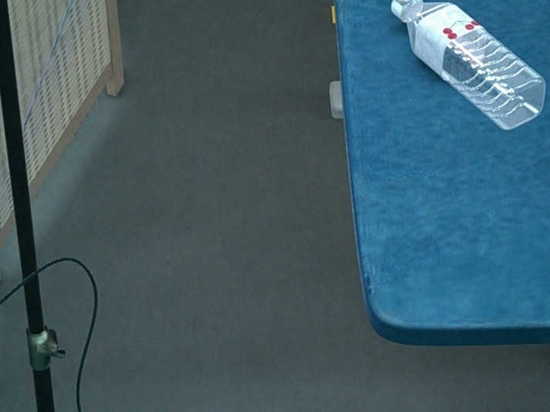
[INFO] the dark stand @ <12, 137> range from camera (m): 2.2
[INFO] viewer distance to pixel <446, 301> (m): 2.2
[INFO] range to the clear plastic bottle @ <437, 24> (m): 2.5
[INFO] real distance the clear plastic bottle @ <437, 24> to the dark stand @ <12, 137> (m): 0.6
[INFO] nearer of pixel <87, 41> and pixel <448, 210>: pixel <448, 210>
